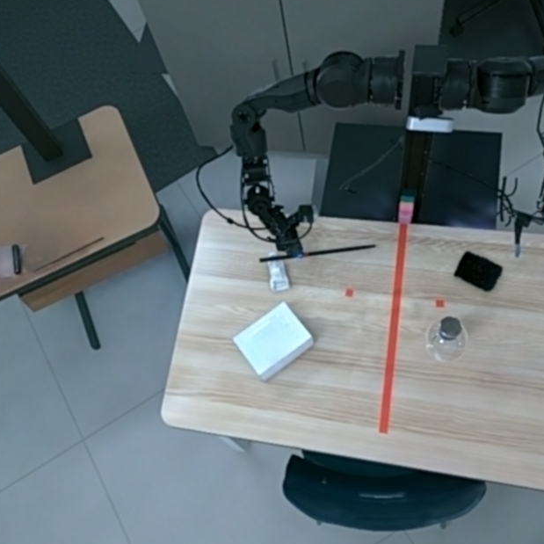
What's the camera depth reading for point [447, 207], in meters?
2.00m, roughly.
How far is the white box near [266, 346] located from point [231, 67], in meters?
roughly 1.08m
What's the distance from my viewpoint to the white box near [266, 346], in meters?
It's roughly 1.59m from the lens.
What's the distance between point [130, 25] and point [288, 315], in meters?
Roughly 2.10m in a straight line.
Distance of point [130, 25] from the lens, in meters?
Roughly 3.11m from the viewpoint.
